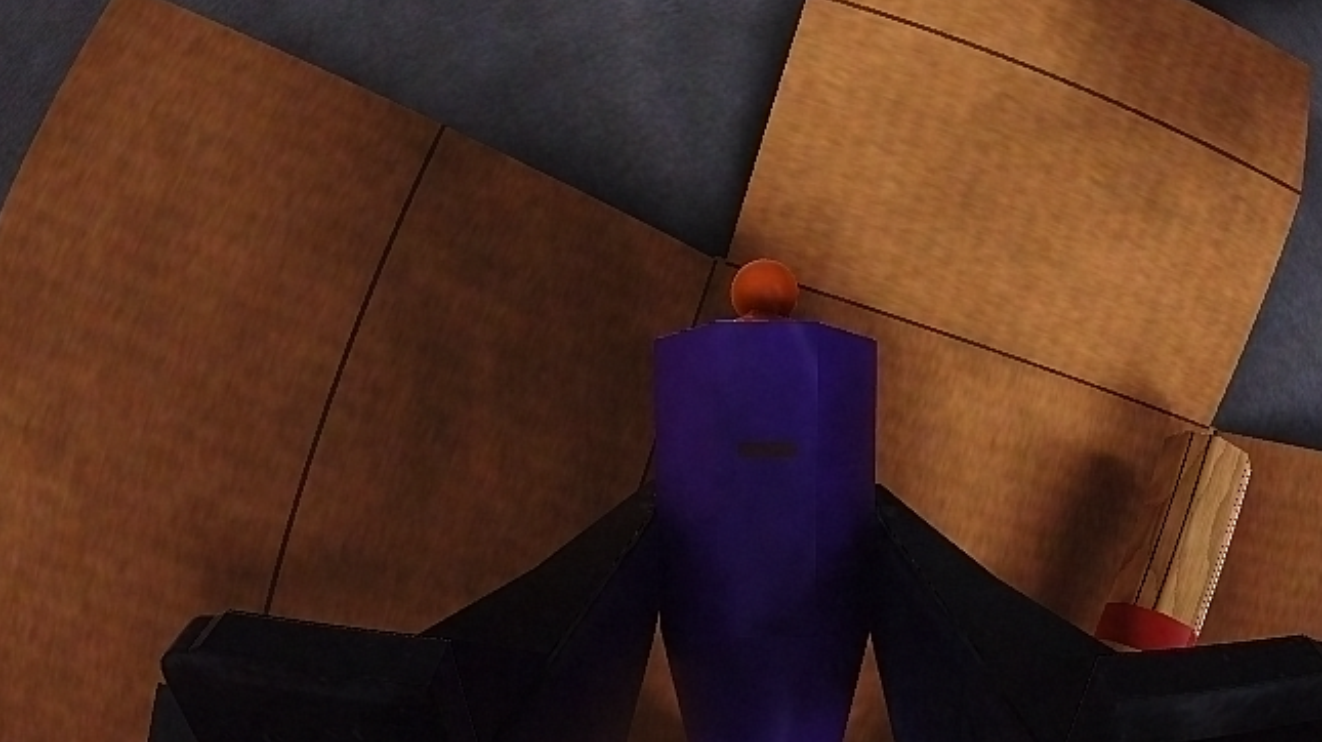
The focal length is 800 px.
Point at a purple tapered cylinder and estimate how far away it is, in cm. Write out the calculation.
Pixel: (740, 413)
Opposite edges: (658, 550), (872, 550)
Size in the image = 872 - 658 = 214 px
True size ≈ 3.1 cm
Depth = focal length × true size / size in the image = 800 × 3.1 / 214 = 11.6 cm
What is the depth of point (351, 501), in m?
0.131
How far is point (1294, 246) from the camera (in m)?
0.189
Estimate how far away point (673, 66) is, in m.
0.183
